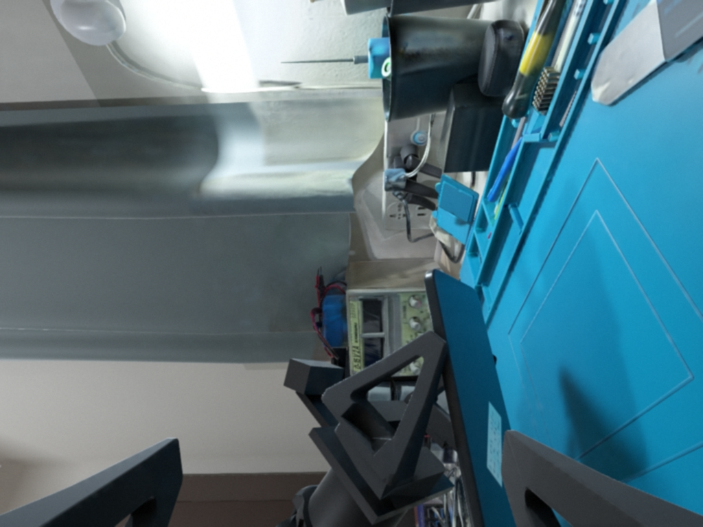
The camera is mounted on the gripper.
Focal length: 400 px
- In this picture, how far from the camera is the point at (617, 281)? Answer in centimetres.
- 21.7 centimetres
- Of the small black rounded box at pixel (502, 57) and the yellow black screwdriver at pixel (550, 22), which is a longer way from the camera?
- the small black rounded box
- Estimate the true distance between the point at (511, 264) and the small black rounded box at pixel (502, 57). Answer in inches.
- 6.9 inches
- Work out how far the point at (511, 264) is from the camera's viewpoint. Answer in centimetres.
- 36.3 centimetres
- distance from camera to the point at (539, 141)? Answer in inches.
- 11.2 inches
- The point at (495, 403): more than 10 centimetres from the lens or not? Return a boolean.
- true
